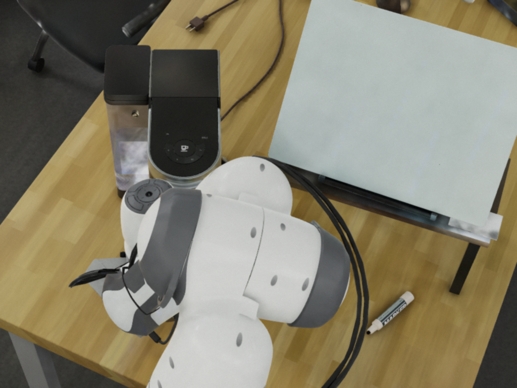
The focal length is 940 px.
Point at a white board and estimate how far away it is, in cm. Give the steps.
Position in the image: (394, 75)
Edges: (289, 77), (514, 142)
Size in pixels = √((514 − 289)² + (142 − 77)²) = 234 px
True size ≈ 38.3 cm
Depth = focal length × true size / size in pixels = 940 × 38.3 / 234 = 153.9 cm
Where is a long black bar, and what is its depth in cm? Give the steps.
Position in the image: (329, 182)
Edges: (318, 177), (436, 217)
Size in pixels = √((436 − 318)² + (217 − 177)²) = 125 px
True size ≈ 20.7 cm
Depth = focal length × true size / size in pixels = 940 × 20.7 / 125 = 155.7 cm
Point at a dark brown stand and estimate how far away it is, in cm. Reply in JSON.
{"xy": [399, 213], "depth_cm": 157.7}
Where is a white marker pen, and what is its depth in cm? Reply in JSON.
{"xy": [403, 303], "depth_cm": 167.9}
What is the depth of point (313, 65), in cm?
157.4
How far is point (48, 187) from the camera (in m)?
1.816
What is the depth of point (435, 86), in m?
1.531
